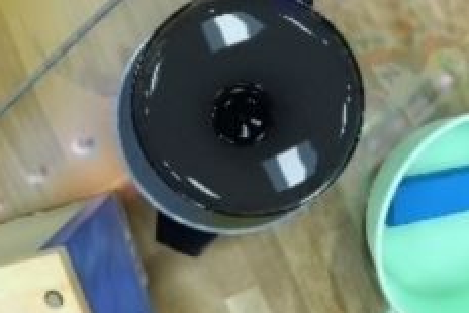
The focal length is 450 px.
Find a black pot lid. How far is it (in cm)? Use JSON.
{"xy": [247, 106], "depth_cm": 19.6}
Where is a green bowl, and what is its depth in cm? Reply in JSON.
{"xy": [415, 271], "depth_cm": 31.9}
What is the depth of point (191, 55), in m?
0.205
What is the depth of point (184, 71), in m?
0.207
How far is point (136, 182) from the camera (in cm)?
23.3
